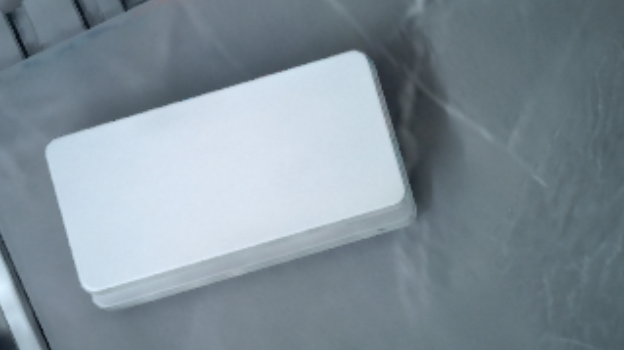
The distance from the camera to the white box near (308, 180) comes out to 1.2 metres.
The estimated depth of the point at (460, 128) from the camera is 1.2 metres.
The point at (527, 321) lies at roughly 1.2 metres from the camera.
